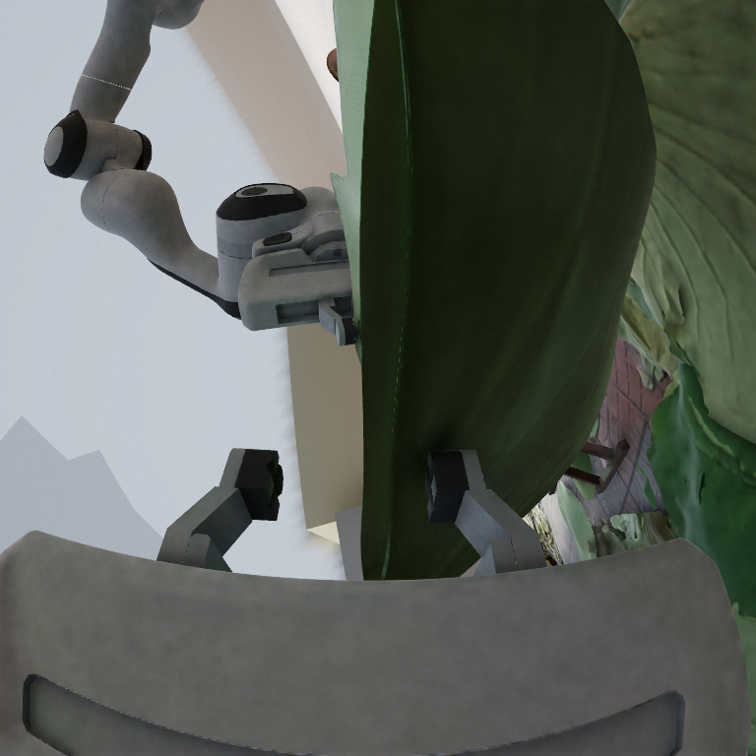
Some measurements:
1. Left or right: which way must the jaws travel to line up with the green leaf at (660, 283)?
right
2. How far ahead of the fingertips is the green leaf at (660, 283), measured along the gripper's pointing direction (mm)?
215 mm
